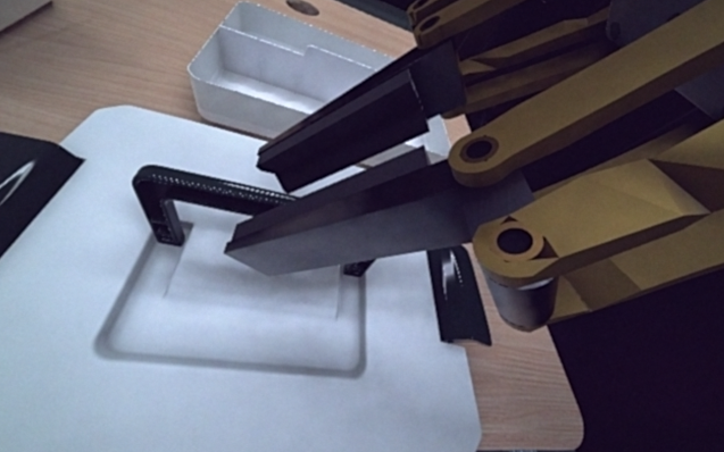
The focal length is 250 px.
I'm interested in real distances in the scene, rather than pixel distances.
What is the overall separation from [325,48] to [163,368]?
33.0 cm

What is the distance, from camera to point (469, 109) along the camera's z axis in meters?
0.10

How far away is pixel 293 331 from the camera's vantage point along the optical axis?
4.72 inches

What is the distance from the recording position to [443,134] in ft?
0.84

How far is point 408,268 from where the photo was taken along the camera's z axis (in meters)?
0.16

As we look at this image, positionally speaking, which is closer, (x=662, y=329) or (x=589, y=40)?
(x=662, y=329)

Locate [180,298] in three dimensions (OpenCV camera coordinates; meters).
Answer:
(-0.084, 0.033, 0.106)

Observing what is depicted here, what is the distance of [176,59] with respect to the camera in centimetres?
22.0

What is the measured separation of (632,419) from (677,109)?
998 mm

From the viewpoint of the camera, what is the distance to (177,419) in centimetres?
8.3

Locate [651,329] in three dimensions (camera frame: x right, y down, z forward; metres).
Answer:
(0.846, 0.312, 0.849)

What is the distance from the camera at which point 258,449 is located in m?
0.09

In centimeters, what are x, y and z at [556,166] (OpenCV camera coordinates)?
(85.3, -26.8, 125.6)

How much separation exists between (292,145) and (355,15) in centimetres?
47.7

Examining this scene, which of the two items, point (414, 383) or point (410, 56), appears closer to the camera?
point (410, 56)

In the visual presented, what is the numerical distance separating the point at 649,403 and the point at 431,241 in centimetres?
118.6

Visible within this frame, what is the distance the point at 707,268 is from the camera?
0.156 feet

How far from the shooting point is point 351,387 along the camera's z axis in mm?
111

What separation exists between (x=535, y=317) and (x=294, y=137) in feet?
0.30

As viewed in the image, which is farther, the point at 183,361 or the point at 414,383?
the point at 414,383

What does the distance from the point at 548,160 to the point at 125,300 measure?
156.0cm

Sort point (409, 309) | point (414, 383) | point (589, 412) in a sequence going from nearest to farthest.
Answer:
point (414, 383)
point (409, 309)
point (589, 412)

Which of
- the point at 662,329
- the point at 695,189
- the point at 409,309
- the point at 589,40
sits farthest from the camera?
the point at 589,40
